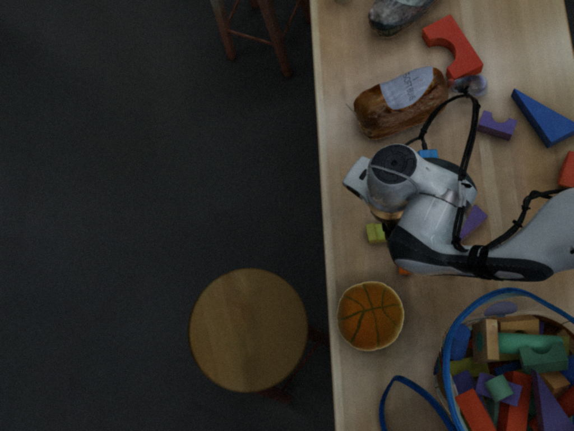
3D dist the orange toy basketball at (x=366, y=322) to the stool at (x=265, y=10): 1.38 meters.
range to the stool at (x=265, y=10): 2.25 meters.
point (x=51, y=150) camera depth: 2.73 meters.
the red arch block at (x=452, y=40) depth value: 1.46 meters.
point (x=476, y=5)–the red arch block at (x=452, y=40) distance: 0.13 meters.
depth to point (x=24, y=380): 2.48 meters.
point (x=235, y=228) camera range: 2.52 meters.
